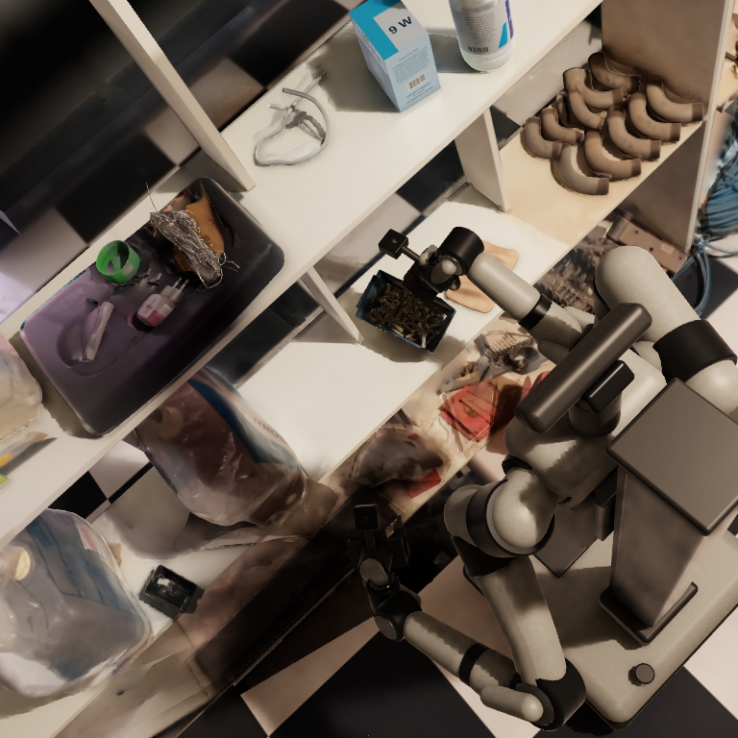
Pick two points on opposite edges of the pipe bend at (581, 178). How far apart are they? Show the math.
Actual size ≈ 13.7 cm
Endpoints: (554, 154), (601, 195)
Size in the image = √((601 - 554)² + (195 - 154)²) = 62 px
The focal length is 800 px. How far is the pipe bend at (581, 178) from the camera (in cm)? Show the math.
Depth = focal length × actual size / size in the image = 800 × 13.7 / 62 = 176.8 cm
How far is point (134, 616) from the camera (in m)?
1.478
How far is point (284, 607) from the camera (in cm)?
203.3
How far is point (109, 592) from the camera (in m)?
1.447
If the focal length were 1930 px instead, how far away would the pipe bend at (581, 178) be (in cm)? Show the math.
Depth = focal length × actual size / size in the image = 1930 × 13.7 / 62 = 426.5 cm
